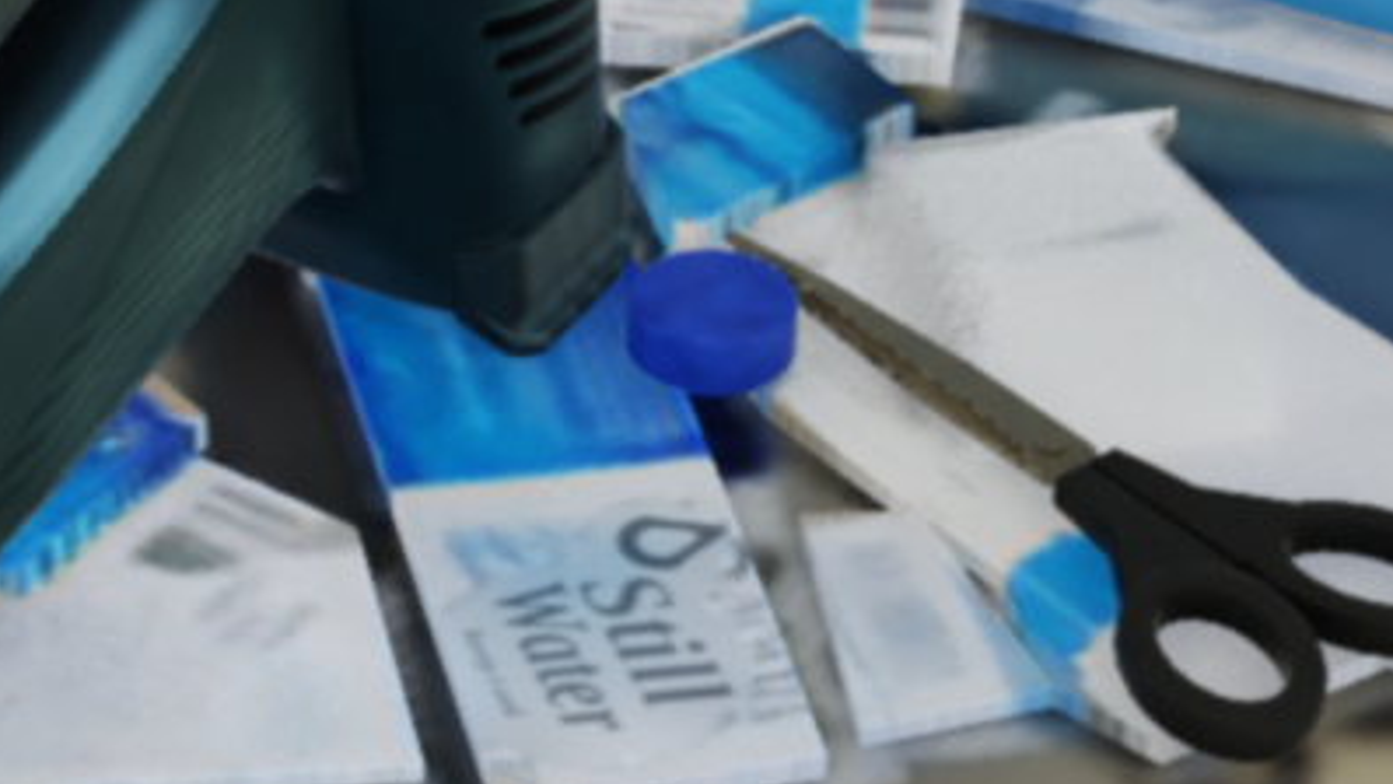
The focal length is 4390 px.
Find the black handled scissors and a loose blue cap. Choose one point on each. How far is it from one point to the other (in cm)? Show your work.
Black handled scissors: pixel (1251, 547), depth ≈ 70.2 cm
Loose blue cap: pixel (698, 313), depth ≈ 74.2 cm
Offset across the image ≈ 9.8 cm
Depth offset = 74.2 - 70.2 = 4.0 cm
Straight-line distance = sqrt(offset across the image^2 + depth offset^2) = sqrt(9.8^2 + 4.0^2) = 10.6 cm
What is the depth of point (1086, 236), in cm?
78.4
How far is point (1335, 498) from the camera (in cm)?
72.6
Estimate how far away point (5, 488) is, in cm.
65.7
